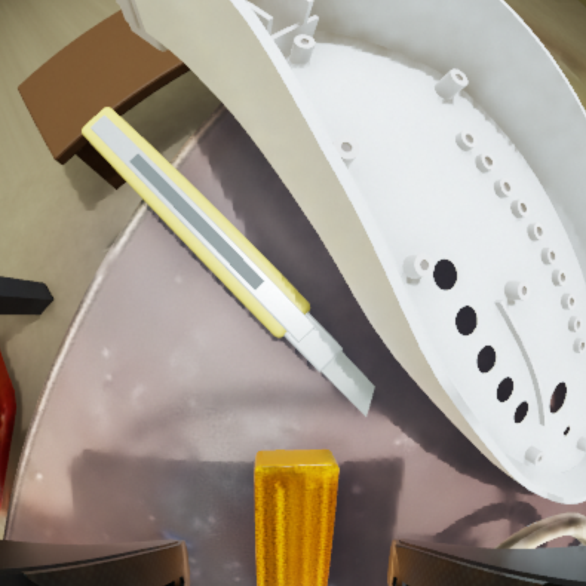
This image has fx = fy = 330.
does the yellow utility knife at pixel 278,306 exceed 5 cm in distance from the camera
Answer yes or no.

yes

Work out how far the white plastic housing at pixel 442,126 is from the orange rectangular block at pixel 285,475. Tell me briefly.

I get 10.7 cm.

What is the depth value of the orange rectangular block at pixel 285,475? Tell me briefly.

It's about 8.0 cm away.

